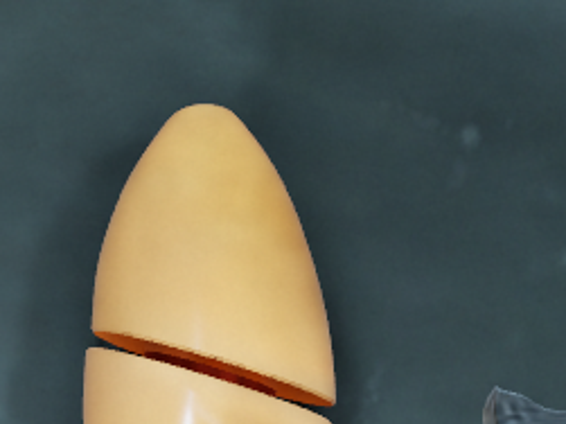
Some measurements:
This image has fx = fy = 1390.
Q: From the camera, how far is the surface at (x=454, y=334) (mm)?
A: 224 mm
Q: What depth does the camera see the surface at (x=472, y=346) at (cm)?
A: 22.4 cm
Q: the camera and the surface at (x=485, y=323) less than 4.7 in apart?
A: no
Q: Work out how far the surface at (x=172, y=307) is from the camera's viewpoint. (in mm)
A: 184 mm
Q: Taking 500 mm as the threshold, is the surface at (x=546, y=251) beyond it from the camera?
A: no
